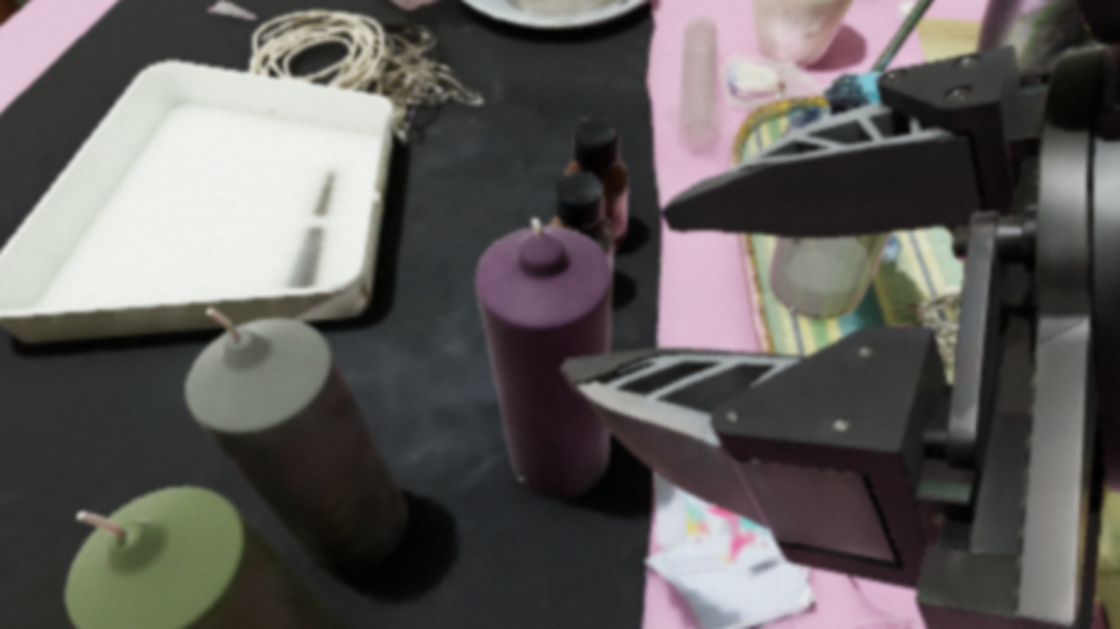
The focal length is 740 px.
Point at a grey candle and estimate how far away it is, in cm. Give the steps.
Position in the image: (292, 387)
Opposite edges: (243, 477), (350, 390)
Size in the image = √((350 - 243)² + (477 - 390)²) = 138 px
Real size ≈ 3.7 cm
Depth = focal length · real size / size in the image = 740 · 3.7 / 138 = 19.8 cm
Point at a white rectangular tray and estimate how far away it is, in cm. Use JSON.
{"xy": [210, 217], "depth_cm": 37.1}
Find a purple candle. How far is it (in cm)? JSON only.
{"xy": [549, 315], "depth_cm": 20.2}
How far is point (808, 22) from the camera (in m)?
0.443
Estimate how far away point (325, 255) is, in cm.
35.7
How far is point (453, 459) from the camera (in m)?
0.294
